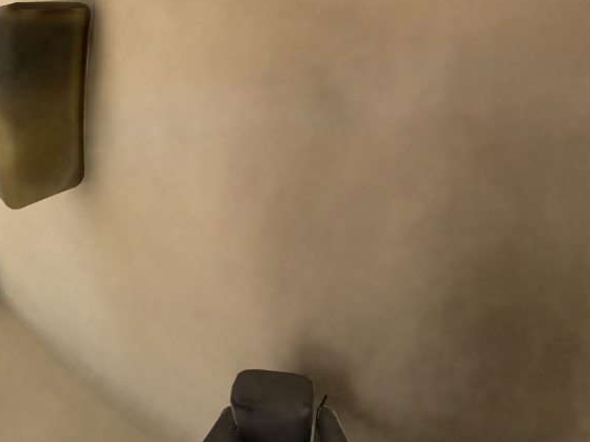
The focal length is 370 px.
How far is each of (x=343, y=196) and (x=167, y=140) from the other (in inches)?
2.32

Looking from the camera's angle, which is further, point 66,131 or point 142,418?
point 142,418

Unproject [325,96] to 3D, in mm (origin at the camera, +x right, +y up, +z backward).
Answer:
(7, 27, -76)

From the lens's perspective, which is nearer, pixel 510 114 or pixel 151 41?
pixel 510 114

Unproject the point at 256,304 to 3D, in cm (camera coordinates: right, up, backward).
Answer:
(-1.1, -2.5, -10.6)

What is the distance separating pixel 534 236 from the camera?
0.061 m

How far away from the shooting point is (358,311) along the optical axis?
8.8cm

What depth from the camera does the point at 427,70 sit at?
0.207 ft

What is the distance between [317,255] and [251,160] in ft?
0.096

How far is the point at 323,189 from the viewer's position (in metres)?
0.083

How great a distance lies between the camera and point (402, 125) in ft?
0.227

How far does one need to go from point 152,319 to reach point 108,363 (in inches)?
3.59

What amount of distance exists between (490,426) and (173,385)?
0.455ft

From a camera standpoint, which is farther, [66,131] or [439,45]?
[66,131]

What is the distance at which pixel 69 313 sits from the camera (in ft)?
0.693

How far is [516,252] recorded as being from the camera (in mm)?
63

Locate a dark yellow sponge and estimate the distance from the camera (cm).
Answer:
(39,62), 9.5 cm

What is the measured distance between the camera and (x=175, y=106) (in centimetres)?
10.0
